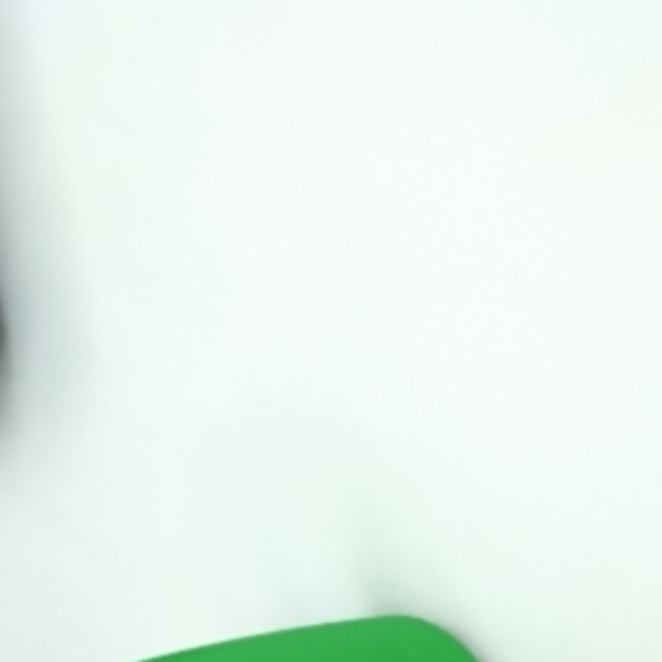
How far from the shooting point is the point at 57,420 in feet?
1.564

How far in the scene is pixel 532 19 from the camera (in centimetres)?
33.7

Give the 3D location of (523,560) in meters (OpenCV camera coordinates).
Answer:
(0.041, 0.049, 0.366)

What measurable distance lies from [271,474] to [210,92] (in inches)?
3.63

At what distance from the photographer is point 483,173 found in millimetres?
353

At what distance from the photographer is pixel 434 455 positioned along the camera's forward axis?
37.9 centimetres

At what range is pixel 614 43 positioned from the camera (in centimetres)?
32.5

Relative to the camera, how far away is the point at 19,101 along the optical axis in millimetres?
460

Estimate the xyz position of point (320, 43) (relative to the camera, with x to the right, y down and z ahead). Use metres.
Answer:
(-0.002, -0.063, 0.379)

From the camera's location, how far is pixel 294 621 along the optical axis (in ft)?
1.387

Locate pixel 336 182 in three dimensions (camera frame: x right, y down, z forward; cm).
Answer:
(0.1, -3.3, 38.3)

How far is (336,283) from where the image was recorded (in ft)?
1.278

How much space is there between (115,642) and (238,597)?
58mm

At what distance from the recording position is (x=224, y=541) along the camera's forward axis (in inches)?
17.16
